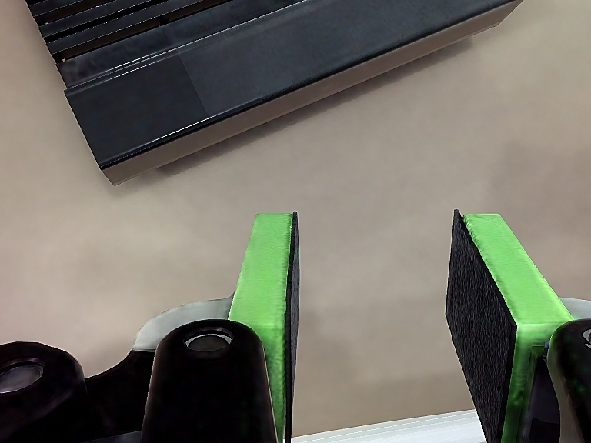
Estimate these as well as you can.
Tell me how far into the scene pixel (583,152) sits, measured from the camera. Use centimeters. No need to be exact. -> 28 cm.
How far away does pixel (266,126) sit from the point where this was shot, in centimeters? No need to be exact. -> 26 cm.
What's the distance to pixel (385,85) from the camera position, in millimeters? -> 269 mm.
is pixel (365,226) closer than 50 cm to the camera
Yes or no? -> Yes.
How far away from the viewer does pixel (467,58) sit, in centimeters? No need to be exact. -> 28 cm.
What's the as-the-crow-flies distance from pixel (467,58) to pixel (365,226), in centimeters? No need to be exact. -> 10 cm.
